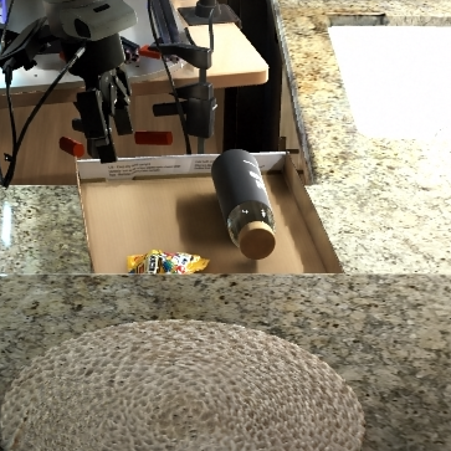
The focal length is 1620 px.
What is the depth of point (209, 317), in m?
1.883
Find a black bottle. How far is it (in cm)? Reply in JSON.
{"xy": [235, 195], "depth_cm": 227.0}
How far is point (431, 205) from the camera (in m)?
2.409
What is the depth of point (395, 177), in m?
2.491
